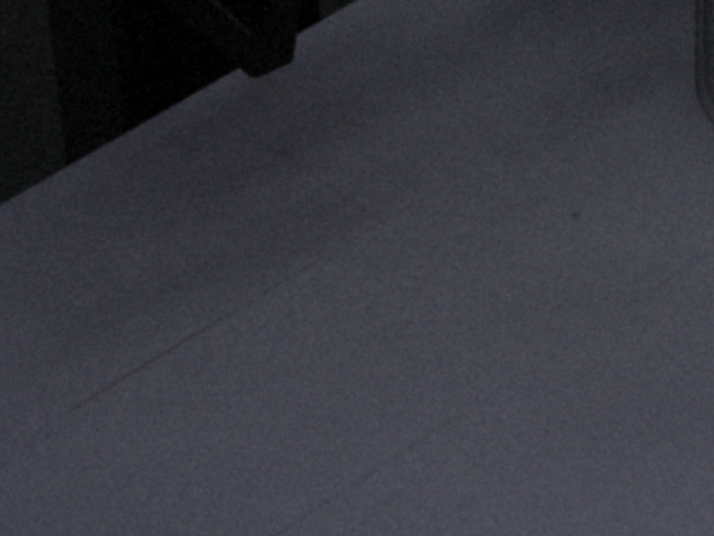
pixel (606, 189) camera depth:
1.3 m.
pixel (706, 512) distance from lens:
1.2 m.
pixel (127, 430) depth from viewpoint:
1.2 m.
